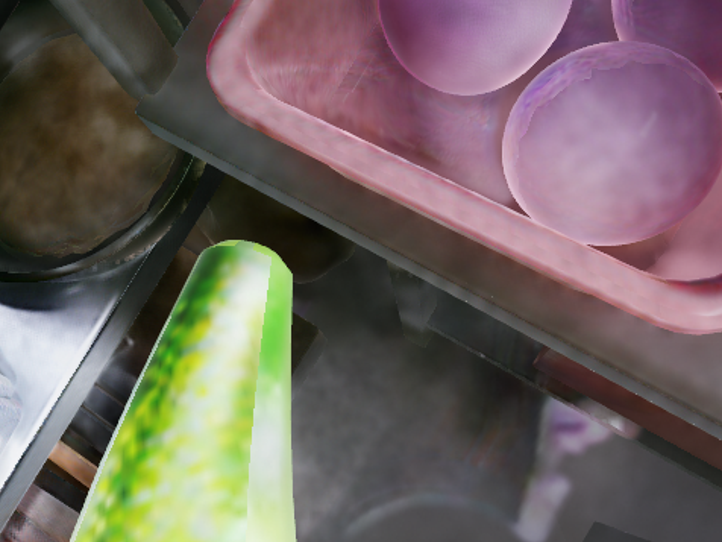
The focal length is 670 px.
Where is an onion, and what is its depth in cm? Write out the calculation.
Location: (571, 160)
Edges: (520, 94), (711, 189)
Span in pixels = sqrt((711 - 520)**2 + (189 - 94)**2) = 213 px
Real span ~ 7.0 cm
Distance = focal length * real span / span in pixels = 670 * 7.0 / 213 = 22.0 cm
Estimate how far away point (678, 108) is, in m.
0.208
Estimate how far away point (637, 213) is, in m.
0.222
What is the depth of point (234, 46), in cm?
23.8
